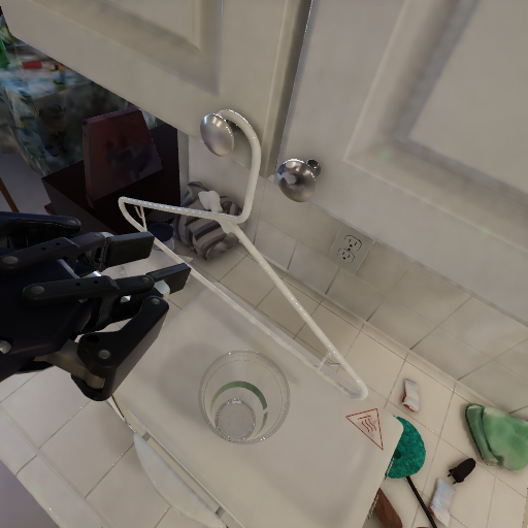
- Jaw opening for the clear cup at (249,382), in mm?
- 93 millimetres
- Can you tell me which is farther away, the white coat hanger at (226,222) or the small wrapped packet at (409,390)?
- the small wrapped packet
- what is distance between the small wrapped packet at (409,390) and the green cloth at (494,437)
(Unit: mm)
- 165 millimetres
